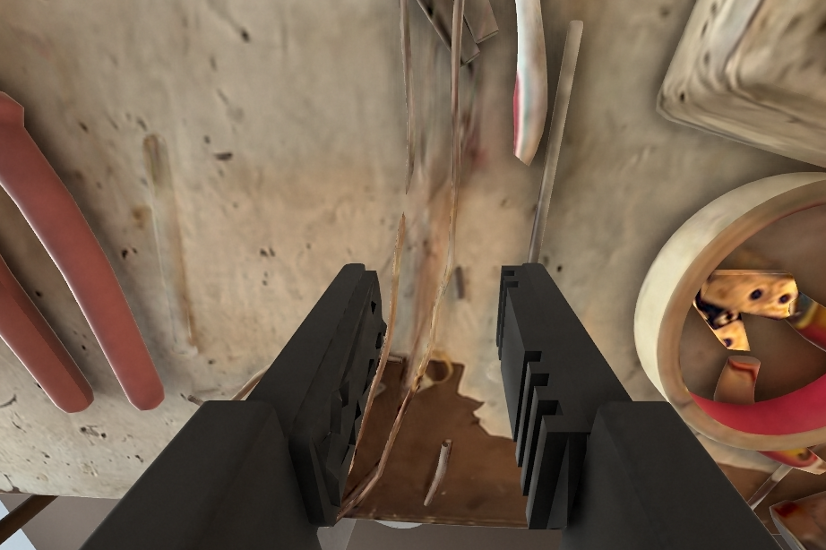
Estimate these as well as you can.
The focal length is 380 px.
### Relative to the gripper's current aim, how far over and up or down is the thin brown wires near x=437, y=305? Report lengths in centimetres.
left by 0.3 cm and down by 3.9 cm

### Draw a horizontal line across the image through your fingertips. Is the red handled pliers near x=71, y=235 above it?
yes

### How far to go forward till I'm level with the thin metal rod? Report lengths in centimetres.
6.8 cm

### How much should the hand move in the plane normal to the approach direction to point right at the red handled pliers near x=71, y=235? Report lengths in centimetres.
left by 13.6 cm and down by 1.3 cm

